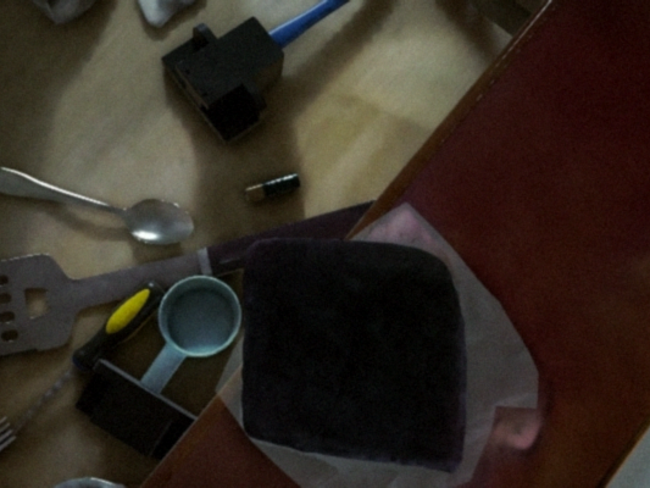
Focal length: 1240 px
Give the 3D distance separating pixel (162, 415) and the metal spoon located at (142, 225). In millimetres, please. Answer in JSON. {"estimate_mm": 181}
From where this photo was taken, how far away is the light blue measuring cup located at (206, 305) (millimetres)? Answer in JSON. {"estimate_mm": 1086}
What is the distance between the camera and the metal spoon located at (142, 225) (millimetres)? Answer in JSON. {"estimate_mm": 1108}
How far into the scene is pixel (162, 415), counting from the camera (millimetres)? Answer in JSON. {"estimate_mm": 1025}
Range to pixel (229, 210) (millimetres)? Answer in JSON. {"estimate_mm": 1117}
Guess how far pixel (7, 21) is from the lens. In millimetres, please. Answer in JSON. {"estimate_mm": 1143}
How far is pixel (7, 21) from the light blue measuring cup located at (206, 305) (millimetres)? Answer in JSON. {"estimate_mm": 326}
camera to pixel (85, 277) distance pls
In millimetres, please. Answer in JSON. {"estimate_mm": 1095}
